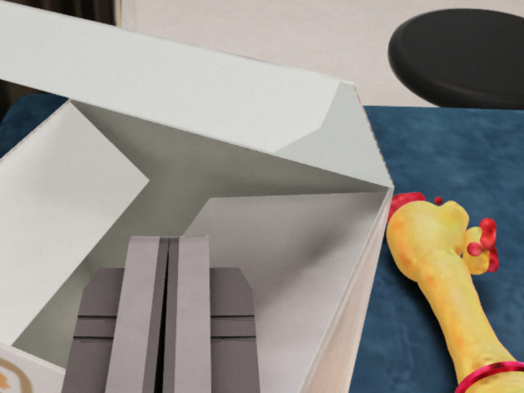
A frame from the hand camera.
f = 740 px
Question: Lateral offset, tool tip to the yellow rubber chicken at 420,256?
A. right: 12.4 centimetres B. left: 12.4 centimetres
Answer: A

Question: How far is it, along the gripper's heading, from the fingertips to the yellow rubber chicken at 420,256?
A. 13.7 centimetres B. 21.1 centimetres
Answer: B

